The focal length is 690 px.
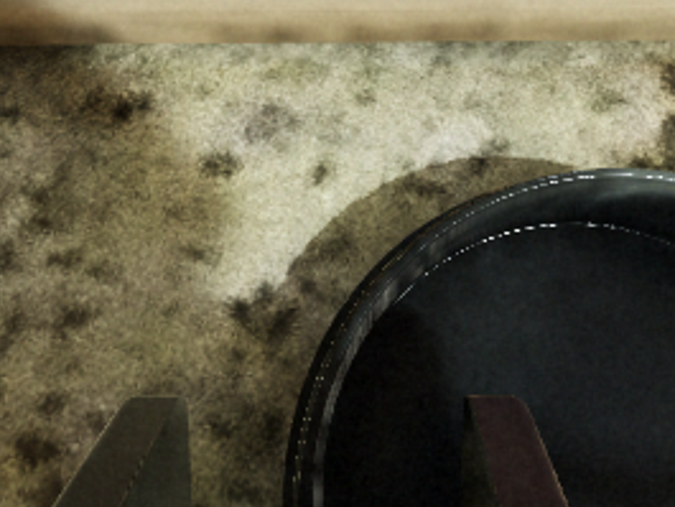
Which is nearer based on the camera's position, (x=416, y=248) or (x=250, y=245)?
(x=416, y=248)

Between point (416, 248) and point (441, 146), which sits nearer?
point (416, 248)

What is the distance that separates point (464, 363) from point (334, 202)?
1.43 inches

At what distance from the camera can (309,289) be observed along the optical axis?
0.123 meters

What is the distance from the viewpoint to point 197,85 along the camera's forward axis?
132mm

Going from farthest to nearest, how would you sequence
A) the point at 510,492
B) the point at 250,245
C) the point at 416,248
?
1. the point at 250,245
2. the point at 416,248
3. the point at 510,492

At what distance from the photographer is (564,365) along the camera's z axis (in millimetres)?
115

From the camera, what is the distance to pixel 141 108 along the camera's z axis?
0.131m

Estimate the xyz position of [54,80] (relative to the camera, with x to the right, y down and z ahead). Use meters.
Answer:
(-0.055, -0.034, 0.133)

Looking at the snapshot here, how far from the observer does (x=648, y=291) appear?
0.117m

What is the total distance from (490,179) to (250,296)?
4.8cm

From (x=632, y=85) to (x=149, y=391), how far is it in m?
0.105

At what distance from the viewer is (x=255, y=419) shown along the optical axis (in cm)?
11.9

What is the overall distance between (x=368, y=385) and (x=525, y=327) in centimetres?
2.8

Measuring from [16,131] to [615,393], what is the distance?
0.117 m

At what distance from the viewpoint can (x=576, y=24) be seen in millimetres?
124

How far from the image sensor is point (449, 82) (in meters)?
0.130

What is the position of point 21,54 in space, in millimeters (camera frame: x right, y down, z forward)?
(-62, -39, 135)

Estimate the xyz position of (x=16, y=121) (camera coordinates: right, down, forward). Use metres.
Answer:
(-0.061, -0.025, 0.132)

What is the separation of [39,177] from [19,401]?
0.130 ft

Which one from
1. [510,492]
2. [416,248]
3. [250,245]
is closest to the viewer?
[510,492]

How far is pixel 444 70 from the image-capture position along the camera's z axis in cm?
13.1
